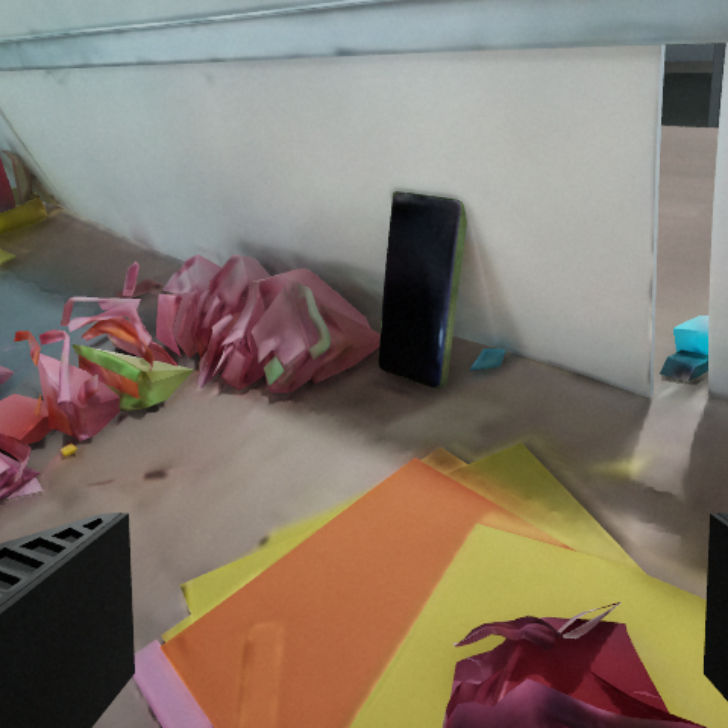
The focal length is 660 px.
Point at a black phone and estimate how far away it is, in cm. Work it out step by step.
Location: (422, 217)
Edge pixels: (408, 379), (431, 195)
Size in pixels = sqrt((431 - 408)^2 + (379 - 195)^2) = 185 px
Physical size: about 15.7 cm
Depth = focal length * physical size / size in pixels = 660 * 15.7 / 185 = 56.0 cm
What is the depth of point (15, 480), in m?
0.544
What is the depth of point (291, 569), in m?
0.428
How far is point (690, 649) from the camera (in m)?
0.338
